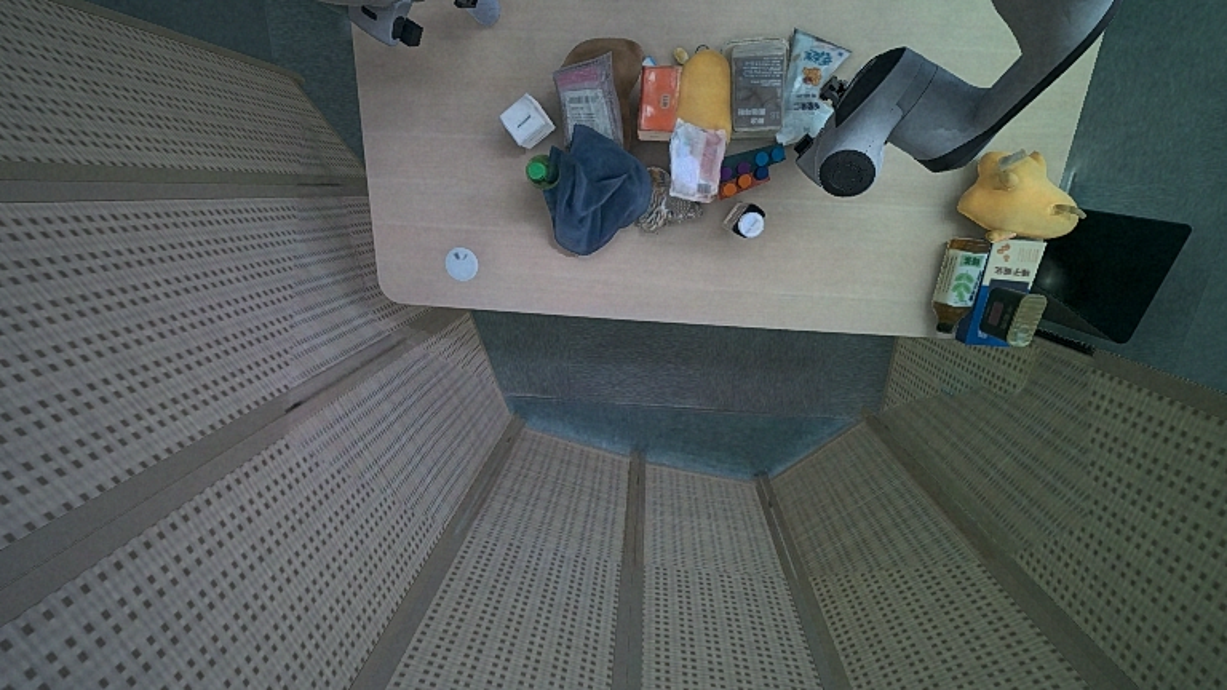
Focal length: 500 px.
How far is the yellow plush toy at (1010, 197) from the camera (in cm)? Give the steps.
Real size: about 19.5 cm
Opposite edges: (981, 158), (1042, 239)
Size in the image = sqrt((1042 - 981)^2 + (239 - 158)^2) = 101 px
Depth = focal length * real size / size in the image = 500 * 19.5 / 101 = 96.5 cm
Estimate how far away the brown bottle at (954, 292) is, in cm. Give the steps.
Real size: about 16.7 cm
Opposite edges: (946, 322), (971, 238)
Size in the image = sqrt((971 - 946)^2 + (322 - 238)^2) = 88 px
Depth = focal length * real size / size in the image = 500 * 16.7 / 88 = 94.9 cm
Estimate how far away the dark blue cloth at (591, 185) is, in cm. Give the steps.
Real size: about 19.2 cm
Opposite edges: (553, 222), (627, 152)
Size in the image = sqrt((627 - 553)^2 + (222 - 152)^2) = 102 px
Depth = focal length * real size / size in the image = 500 * 19.2 / 102 = 94.1 cm
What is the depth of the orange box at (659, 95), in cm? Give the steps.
Real size: about 13.2 cm
Opposite edges: (656, 140), (662, 65)
Size in the image = sqrt((662 - 656)^2 + (140 - 65)^2) = 75 px
Depth = focal length * real size / size in the image = 500 * 13.2 / 75 = 88.0 cm
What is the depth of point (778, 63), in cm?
87.9
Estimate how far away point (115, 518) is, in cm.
63.0
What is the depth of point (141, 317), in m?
0.78
